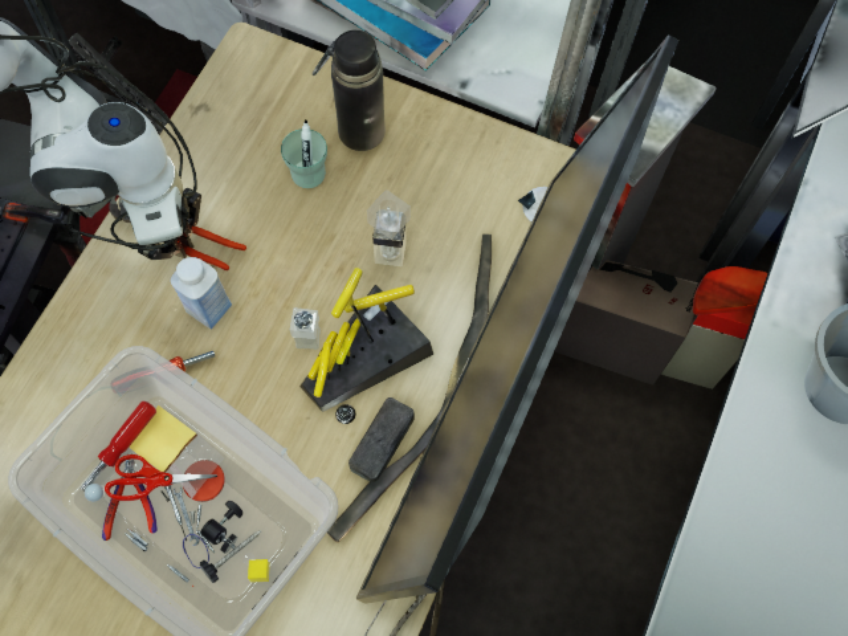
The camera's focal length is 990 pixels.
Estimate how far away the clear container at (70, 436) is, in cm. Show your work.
Real size ≈ 39.9 cm
Edges: (67, 406), (283, 588)
Apparent size = √((283 - 67)² + (588 - 406)²) = 282 px
Distance = focal length · real size / apparent size = 990 · 39.9 / 282 = 140.1 cm
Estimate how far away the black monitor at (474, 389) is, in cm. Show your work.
Real size ≈ 79.0 cm
Edges: (363, 602), (647, 61)
Apparent size = √((647 - 363)² + (602 - 61)²) = 611 px
Distance = focal length · real size / apparent size = 990 · 79.0 / 611 = 128.0 cm
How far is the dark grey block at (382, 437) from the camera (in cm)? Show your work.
Real size ≈ 12.7 cm
Edges: (360, 476), (403, 404)
Apparent size = √((403 - 360)² + (476 - 404)²) = 84 px
Distance = focal length · real size / apparent size = 990 · 12.7 / 84 = 149.7 cm
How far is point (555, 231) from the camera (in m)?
1.301
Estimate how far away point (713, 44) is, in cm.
278.1
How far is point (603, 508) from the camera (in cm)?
226.2
